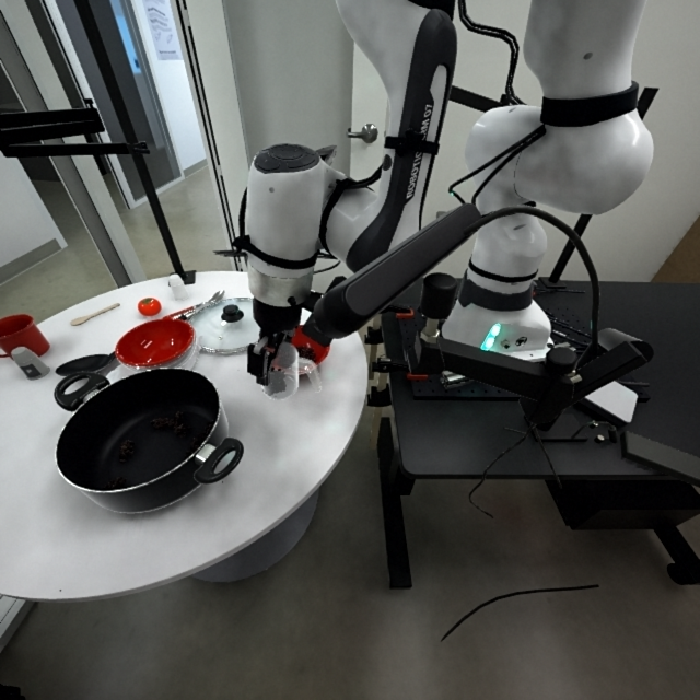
[INFO] estimated depth of the empty red bowl at (170,341): 80.8 centimetres
[INFO] the pot at (158,469) to the measuring cup at (279,386) dist: 26.8 centimetres
[INFO] the measuring cup at (279,386)-the gray shaker at (27,364) closer to camera: the measuring cup
[INFO] Euclidean the surface at (4,490)–the empty red bowl at (170,341): 39.0 centimetres
